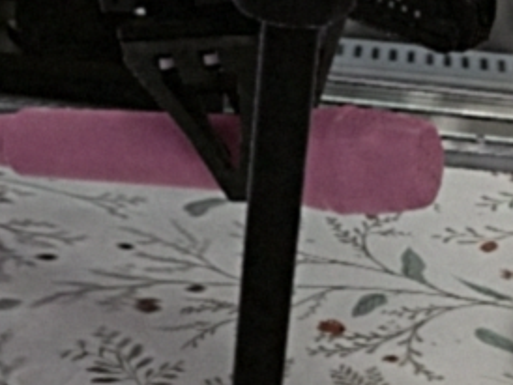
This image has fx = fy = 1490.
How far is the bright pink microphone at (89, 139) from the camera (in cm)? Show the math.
Physical span ≈ 3.2 cm
Opposite edges: (87, 181), (92, 110)
Apparent span = √((92 − 87)² + (181 − 110)²) = 71 px
Depth = focal length × physical span ÷ apparent span = 1490 × 3.2 ÷ 71 = 67.2 cm
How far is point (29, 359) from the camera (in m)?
0.617
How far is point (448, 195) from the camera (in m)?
0.773
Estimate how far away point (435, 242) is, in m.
0.730
